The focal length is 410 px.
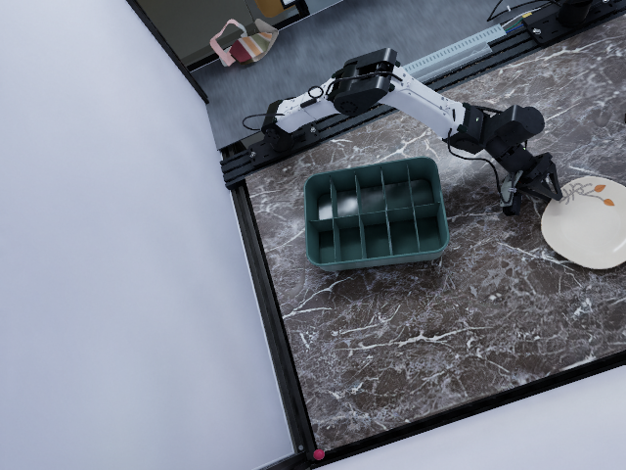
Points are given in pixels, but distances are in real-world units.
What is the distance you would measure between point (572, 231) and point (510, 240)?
122 millimetres

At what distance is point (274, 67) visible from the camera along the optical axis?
124.9 centimetres

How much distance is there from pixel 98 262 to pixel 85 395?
0.527 ft

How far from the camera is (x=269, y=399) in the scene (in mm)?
874

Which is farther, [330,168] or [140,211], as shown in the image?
[330,168]

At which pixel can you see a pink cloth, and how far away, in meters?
(229, 59), 1.282 meters

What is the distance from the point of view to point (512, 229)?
0.911 meters

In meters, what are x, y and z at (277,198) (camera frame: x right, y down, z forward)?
(-0.094, -0.097, 1.091)

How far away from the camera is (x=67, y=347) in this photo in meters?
0.413

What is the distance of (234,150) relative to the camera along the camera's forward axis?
1257 mm

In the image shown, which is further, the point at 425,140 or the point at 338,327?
the point at 425,140

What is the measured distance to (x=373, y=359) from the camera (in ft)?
2.919

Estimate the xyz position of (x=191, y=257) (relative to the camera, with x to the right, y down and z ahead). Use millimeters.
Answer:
(-225, 41, 766)

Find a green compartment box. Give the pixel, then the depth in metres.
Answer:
(406, 206), 0.990 metres

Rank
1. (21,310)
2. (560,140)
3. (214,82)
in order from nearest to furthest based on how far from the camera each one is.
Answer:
(21,310) → (560,140) → (214,82)

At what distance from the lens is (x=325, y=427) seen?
0.867 metres

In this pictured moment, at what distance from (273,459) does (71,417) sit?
0.491 metres

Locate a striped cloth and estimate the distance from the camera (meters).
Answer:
[252, 49], 1.256 meters

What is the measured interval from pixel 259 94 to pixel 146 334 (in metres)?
0.880

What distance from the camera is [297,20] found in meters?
1.286
